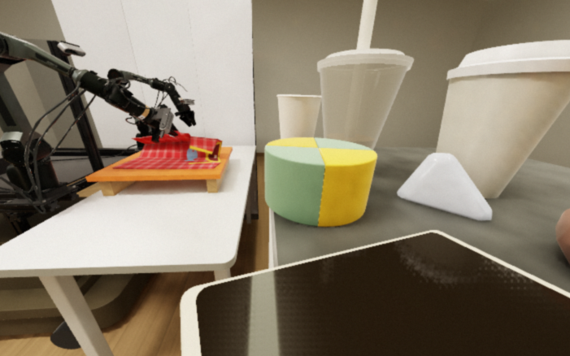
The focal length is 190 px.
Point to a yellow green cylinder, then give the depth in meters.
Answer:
(351,185), 0.120 meters

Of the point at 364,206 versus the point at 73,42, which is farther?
the point at 73,42

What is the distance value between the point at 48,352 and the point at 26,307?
0.838 ft

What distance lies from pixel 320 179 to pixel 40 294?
1477 mm

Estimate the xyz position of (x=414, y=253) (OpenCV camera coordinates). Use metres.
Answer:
(0.064, 0.037, 0.098)

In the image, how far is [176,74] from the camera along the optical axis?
131.7cm

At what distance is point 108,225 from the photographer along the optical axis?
56.3 centimetres

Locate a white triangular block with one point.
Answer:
[452, 190]

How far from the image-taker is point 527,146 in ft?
0.514

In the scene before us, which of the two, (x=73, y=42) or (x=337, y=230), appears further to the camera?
(x=73, y=42)

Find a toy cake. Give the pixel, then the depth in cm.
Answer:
(291, 194), 12.5 cm

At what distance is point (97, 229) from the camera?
54.3 cm

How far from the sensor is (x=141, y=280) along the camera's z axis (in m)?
1.092

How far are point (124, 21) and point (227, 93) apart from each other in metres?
0.748

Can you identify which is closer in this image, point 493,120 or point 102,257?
point 493,120

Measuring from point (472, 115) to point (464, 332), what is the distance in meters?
0.170

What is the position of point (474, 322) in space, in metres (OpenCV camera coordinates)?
(0.065, 0.050, 0.069)

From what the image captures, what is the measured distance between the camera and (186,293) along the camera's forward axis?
2.84 inches

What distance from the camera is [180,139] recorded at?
0.865 m

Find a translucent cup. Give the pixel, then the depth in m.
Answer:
[369, 88], 0.167 m

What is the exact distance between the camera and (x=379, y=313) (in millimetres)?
70

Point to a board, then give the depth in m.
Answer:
[110,186], 0.708 m
